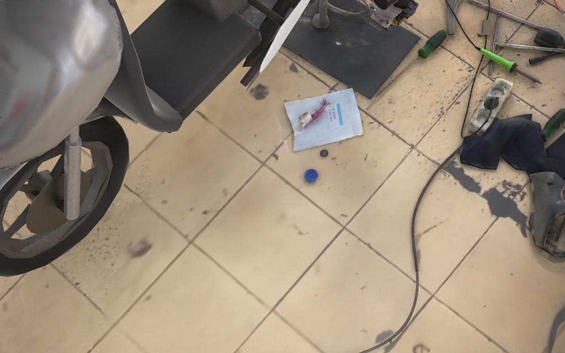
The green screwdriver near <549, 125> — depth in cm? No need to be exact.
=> 240 cm
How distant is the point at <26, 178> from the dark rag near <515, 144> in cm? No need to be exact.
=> 126 cm
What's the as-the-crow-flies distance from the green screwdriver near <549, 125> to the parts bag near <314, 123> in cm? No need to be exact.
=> 64 cm
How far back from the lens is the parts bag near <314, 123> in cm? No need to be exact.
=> 251 cm
